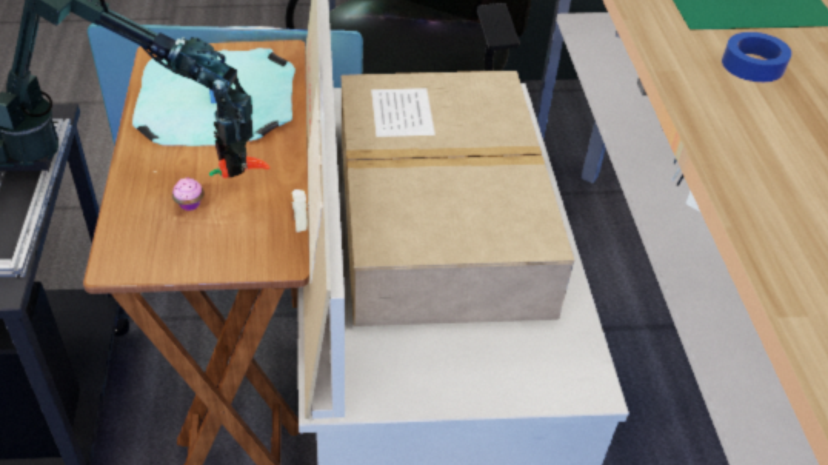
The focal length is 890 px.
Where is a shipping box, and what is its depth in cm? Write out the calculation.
Pixel: (480, 239)
Endpoints: (346, 200), (555, 194)
Apparent span = √((555 - 346)² + (200 - 194)²) = 209 px
Physical span ≈ 33.3 cm
Distance = focal length · physical span / apparent span = 890 · 33.3 / 209 = 141.8 cm
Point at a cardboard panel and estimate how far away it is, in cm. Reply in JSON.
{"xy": [313, 333], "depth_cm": 124.1}
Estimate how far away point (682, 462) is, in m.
1.912
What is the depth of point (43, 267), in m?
2.322
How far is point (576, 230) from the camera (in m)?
2.413
